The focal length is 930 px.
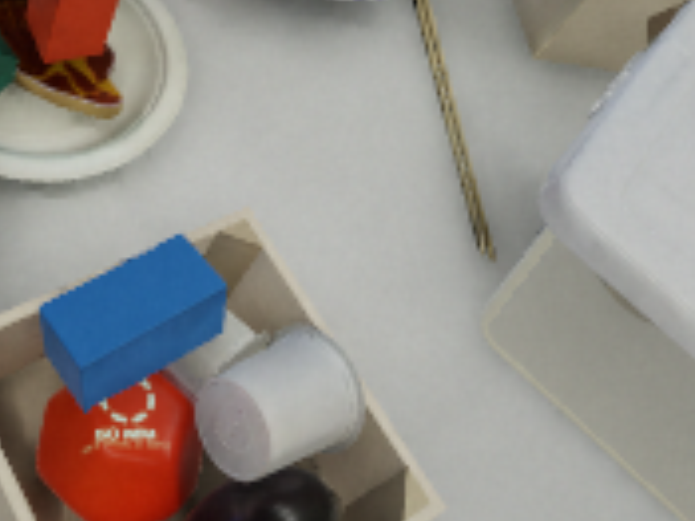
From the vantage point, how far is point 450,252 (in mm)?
487

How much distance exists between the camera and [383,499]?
362 mm

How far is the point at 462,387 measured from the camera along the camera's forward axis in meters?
0.452

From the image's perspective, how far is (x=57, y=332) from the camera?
311 millimetres

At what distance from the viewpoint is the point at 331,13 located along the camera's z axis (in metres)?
0.536

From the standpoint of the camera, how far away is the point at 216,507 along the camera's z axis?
1.097ft

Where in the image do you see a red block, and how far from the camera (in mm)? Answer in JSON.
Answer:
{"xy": [85, 9], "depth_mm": 381}

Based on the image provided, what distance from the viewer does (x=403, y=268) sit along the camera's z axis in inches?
18.51

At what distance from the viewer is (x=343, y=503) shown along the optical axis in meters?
0.396
